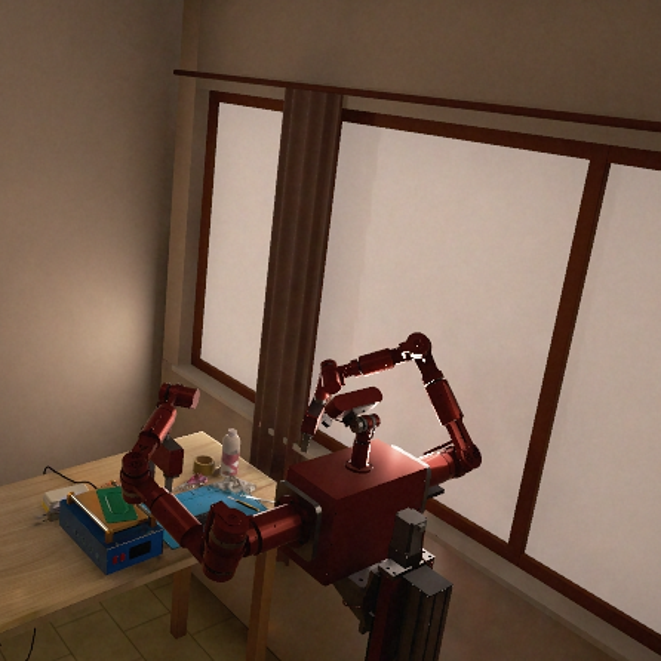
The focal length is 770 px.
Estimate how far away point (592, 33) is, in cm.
170.9
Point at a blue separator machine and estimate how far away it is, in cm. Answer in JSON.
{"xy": [100, 537], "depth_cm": 199.2}
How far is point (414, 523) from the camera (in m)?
1.69
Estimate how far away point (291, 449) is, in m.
2.68
